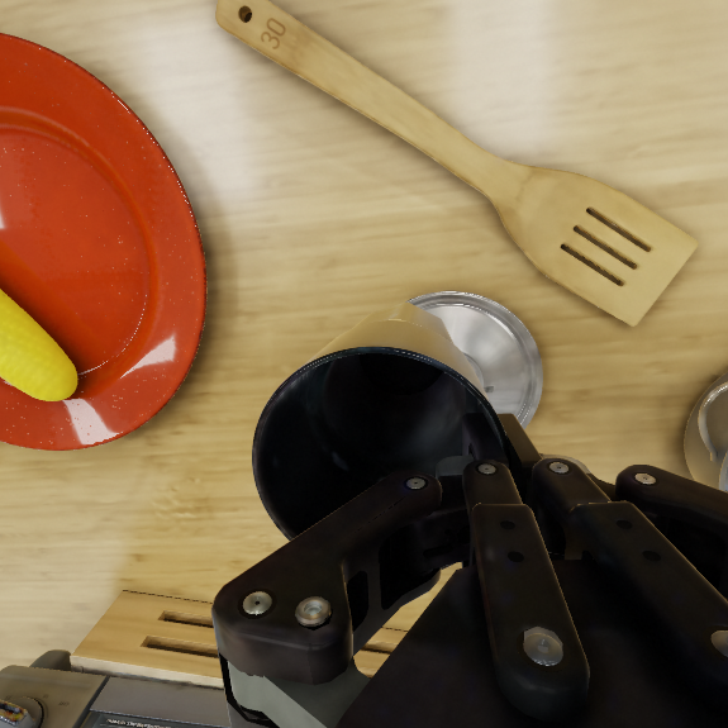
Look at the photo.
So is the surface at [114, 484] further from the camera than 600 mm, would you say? No
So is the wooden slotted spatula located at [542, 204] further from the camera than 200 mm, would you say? Yes
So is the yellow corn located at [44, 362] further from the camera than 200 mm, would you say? Yes
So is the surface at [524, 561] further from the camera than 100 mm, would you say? No
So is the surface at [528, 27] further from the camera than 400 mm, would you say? No
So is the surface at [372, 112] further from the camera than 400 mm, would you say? No
